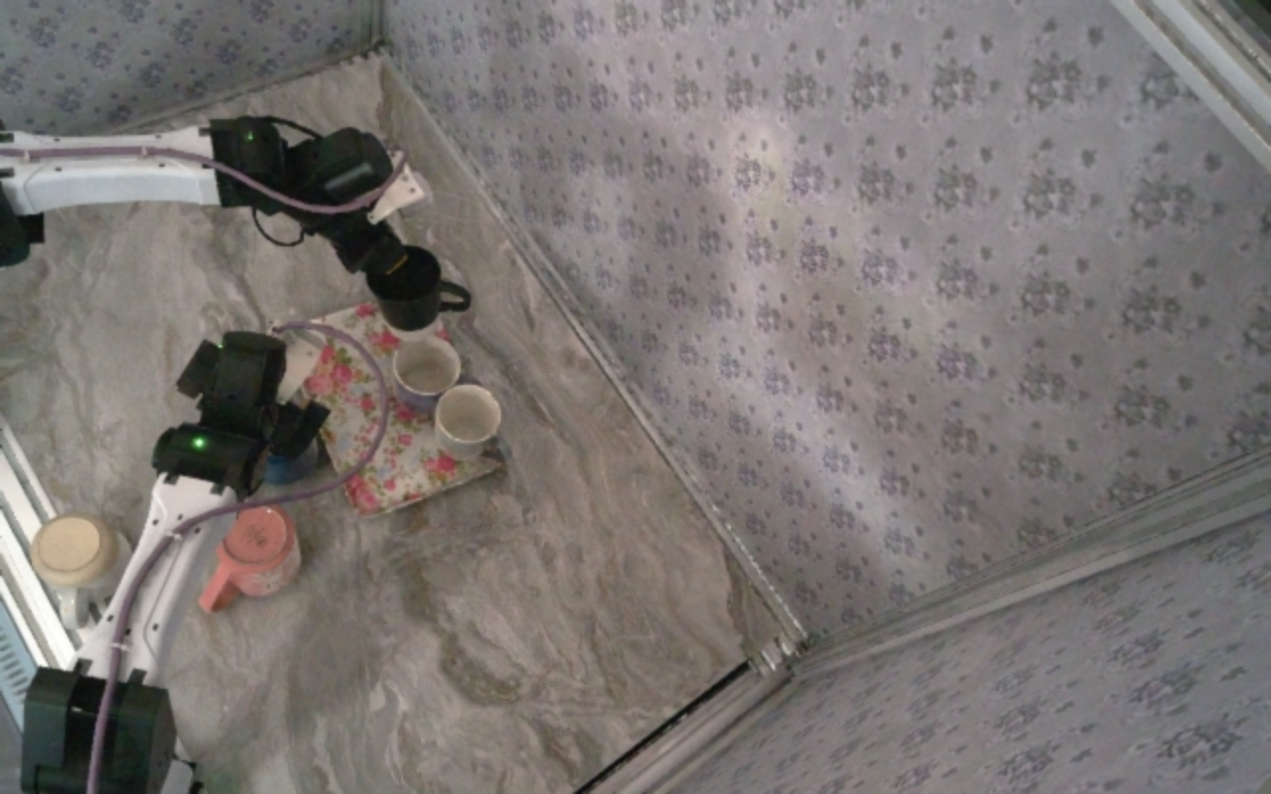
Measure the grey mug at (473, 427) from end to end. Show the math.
Actual size ~ 9.6 cm
Edge pixels: (473, 385), (473, 458)
Size in the image = 458 - 385 = 73 px
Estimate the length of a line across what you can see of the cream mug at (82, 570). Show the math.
Actual size ~ 11.1 cm
Edge pixels: (40, 528), (107, 595)
Size in the image = sqrt((107 - 40)**2 + (595 - 528)**2) = 95 px
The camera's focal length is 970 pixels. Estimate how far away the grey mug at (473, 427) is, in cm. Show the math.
Depth = focal length * actual size / size in the image = 970 * 9.6 / 73 = 127.6 cm
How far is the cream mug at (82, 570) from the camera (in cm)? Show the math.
Depth = focal length * actual size / size in the image = 970 * 11.1 / 95 = 113.3 cm
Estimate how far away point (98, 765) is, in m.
0.687
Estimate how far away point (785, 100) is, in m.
0.929
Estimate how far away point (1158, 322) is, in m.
0.722
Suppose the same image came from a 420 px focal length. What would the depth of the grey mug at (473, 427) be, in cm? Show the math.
Depth = focal length * actual size / size in the image = 420 * 9.6 / 73 = 55.2 cm
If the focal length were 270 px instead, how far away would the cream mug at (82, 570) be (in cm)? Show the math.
Depth = focal length * actual size / size in the image = 270 * 11.1 / 95 = 31.5 cm
